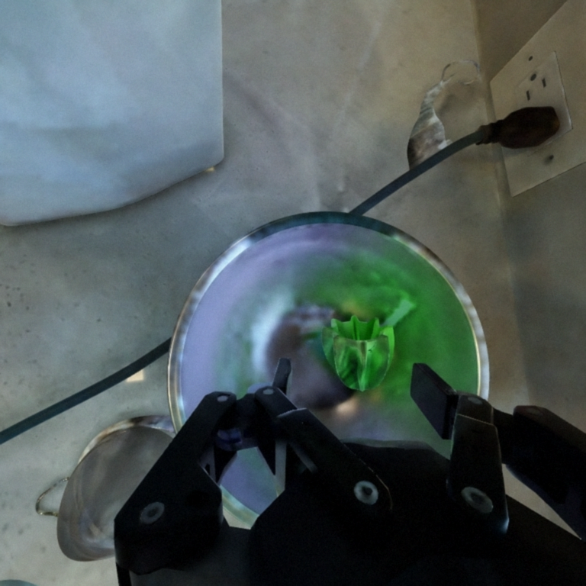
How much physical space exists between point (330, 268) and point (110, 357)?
0.643ft

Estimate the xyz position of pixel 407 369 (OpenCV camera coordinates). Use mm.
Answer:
(96, 64, 216)

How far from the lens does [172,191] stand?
0.228 metres

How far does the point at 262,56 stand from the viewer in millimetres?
249

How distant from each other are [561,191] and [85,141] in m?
0.340

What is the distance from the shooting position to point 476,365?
0.550 ft

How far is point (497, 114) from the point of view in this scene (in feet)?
0.846

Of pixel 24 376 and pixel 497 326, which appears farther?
pixel 497 326

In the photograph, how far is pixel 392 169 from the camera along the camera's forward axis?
256mm

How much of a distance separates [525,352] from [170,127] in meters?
0.358

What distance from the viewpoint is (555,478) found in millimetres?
94

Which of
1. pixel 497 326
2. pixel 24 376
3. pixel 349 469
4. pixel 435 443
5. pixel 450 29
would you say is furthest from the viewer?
pixel 450 29

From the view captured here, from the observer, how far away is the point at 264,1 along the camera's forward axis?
0.253 m

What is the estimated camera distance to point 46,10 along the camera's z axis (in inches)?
3.32

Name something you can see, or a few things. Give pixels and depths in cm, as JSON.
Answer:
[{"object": "power cord plug", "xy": [536, 121], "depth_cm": 20.3}]

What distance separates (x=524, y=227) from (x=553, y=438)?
23.2 centimetres

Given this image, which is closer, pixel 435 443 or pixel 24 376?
pixel 435 443

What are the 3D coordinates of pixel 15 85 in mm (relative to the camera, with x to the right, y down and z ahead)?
(-106, -79, 98)
